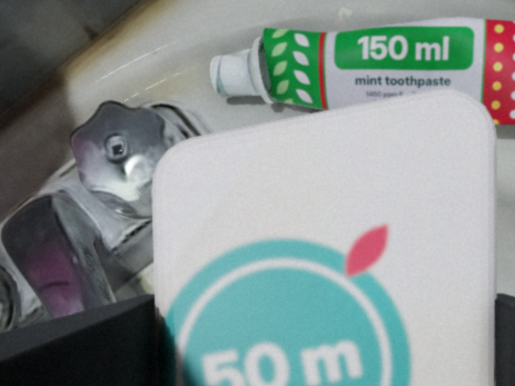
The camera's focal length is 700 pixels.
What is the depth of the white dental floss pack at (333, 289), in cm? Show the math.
Real size ≈ 3.9 cm
Edge pixels: (154, 295), (497, 285)
Apparent size = √((497 − 154)² + (295 − 285)²) = 343 px
Depth = focal length × real size ÷ apparent size = 700 × 3.9 ÷ 343 = 8.0 cm
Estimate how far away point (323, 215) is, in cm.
8.0
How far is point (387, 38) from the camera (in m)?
0.299
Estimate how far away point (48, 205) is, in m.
0.291
